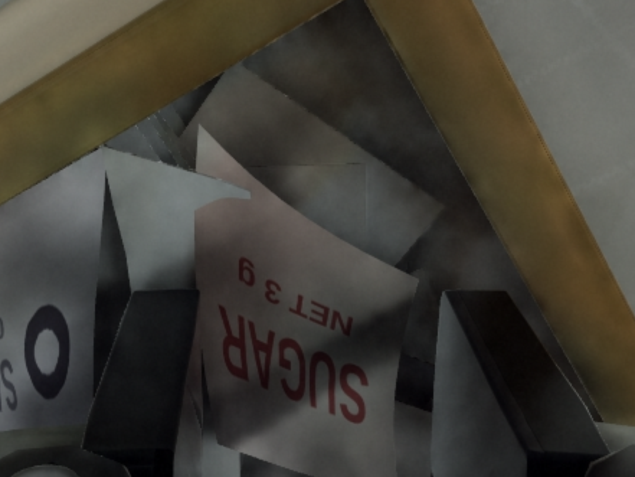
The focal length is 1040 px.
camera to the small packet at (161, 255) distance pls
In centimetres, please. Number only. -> 11
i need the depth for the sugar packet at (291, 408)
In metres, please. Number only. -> 0.11
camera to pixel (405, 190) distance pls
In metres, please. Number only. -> 0.12
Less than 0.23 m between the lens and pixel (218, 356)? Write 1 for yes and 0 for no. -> 1
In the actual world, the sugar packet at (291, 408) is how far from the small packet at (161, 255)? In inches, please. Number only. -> 1
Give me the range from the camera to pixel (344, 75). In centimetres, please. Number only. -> 12
